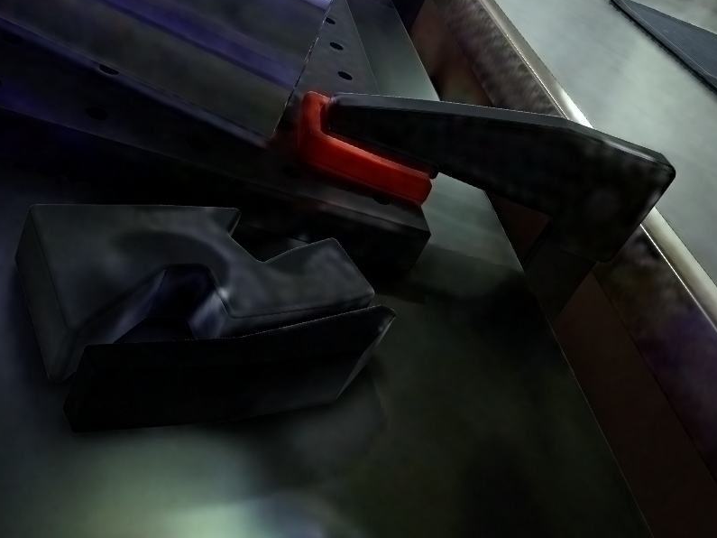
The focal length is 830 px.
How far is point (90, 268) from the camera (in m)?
0.15
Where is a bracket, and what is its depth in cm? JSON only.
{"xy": [259, 362], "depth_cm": 14.3}
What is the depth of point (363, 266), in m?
0.21
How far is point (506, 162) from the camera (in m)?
0.23
